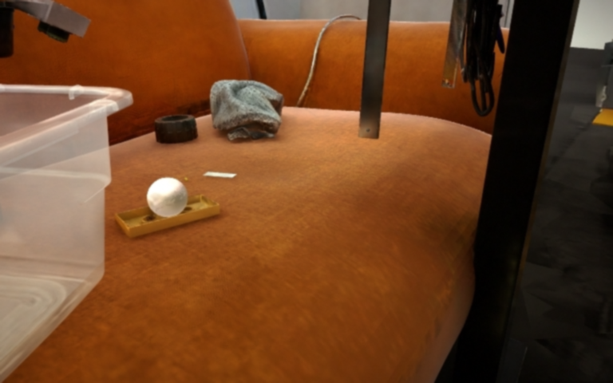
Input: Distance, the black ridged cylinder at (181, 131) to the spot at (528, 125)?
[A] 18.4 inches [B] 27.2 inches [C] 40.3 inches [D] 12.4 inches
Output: [A]
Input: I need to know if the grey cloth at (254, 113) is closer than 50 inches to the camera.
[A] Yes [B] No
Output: [A]
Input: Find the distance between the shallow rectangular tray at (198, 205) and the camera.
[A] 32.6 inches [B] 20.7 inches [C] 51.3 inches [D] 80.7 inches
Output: [B]
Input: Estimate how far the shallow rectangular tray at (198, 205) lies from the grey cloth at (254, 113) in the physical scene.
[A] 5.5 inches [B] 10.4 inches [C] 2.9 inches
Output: [B]
